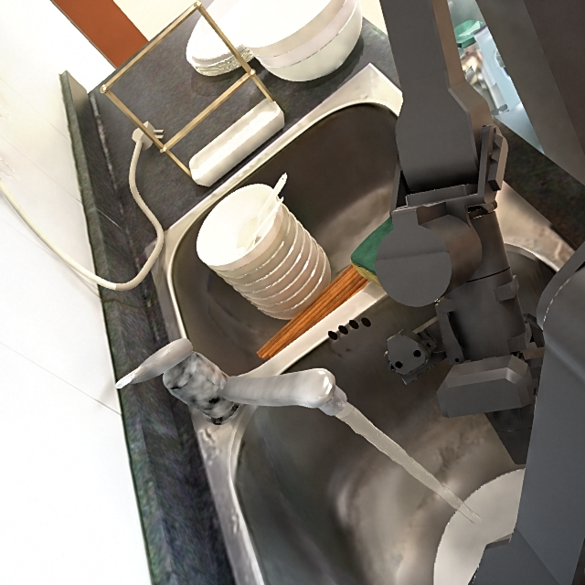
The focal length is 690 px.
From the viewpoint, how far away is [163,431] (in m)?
0.667

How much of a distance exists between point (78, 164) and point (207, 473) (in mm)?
595

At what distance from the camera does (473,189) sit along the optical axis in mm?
506

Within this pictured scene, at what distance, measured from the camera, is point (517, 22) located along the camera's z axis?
841mm

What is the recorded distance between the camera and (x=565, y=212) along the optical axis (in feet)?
1.899

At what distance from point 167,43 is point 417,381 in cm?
84.5

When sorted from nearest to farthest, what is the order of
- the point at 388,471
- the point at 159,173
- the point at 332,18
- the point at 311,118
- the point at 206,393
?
the point at 206,393 → the point at 388,471 → the point at 332,18 → the point at 311,118 → the point at 159,173

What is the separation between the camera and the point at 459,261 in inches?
18.49

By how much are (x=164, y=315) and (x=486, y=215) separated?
415mm

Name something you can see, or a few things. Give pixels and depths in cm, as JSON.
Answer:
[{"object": "wooden chopstick", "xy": [276, 345], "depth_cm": 82.9}, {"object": "small bowl", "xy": [273, 289], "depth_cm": 80.9}, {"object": "gold metal rack", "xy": [165, 147], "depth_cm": 87.6}, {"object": "white power cord", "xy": [55, 247], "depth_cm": 75.8}]

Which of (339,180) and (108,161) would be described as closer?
(339,180)

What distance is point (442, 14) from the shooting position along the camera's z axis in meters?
0.508

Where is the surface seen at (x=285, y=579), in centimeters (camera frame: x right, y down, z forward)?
(-0.6, 23.7, 57.4)

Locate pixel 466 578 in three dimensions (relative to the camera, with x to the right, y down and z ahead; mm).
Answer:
(145, 238, 578)

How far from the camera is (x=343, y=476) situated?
736mm

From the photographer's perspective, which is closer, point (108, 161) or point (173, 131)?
point (173, 131)

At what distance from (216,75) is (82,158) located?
0.242m

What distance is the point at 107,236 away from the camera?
2.951 feet
